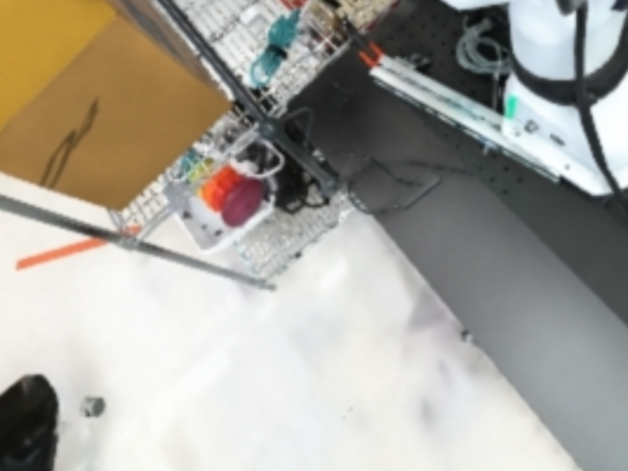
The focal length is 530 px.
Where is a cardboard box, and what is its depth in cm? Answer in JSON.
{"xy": [151, 85], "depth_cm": 89.4}
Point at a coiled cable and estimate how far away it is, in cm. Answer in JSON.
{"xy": [483, 27], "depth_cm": 84.4}
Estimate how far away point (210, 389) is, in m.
1.644
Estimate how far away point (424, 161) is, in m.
0.843
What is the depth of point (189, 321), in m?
1.746
